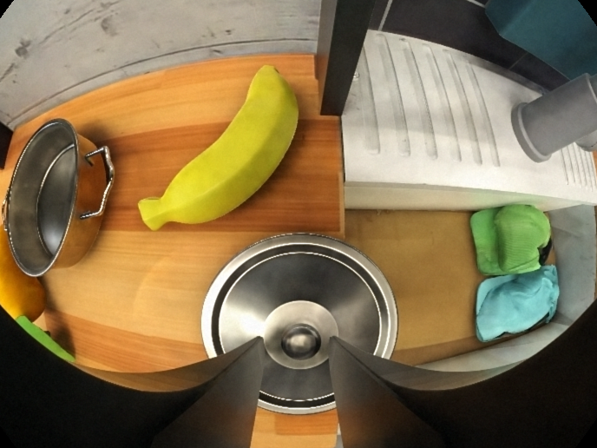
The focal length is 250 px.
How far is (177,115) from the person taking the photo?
124mm

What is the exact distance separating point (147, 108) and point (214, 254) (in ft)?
0.34

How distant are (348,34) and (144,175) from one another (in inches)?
4.89

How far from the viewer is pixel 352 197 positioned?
0.17 metres

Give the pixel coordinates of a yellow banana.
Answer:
(231,176)

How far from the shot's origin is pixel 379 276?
113mm

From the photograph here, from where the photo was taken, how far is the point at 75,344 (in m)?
0.11

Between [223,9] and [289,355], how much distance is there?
6.81 inches

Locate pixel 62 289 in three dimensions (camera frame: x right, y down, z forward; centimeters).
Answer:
(-16.6, 4.7, 11.3)

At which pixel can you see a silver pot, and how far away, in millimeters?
(55,213), 116 millimeters

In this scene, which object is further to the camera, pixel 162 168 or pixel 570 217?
pixel 570 217

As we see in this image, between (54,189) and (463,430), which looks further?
(54,189)

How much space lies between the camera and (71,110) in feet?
0.41

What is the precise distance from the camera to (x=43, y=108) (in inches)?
4.74

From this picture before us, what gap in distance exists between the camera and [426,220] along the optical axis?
0.22 metres

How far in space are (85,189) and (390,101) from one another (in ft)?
0.59

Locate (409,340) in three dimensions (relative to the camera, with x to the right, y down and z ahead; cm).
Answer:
(10.1, 10.6, 19.3)

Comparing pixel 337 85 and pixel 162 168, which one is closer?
pixel 337 85

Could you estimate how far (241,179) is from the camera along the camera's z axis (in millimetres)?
96
